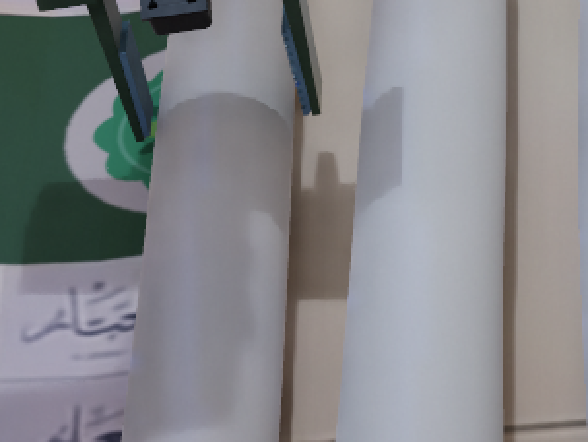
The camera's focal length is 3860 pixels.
point <387, 14> z distance from camera:
5.4 ft
sensor-to-point <259, 340> distance:
4.9 ft
depth at point <175, 344>:
4.9 ft
point <210, 103> camera distance:
5.3 ft
depth reading for point <136, 78>:
5.3 ft
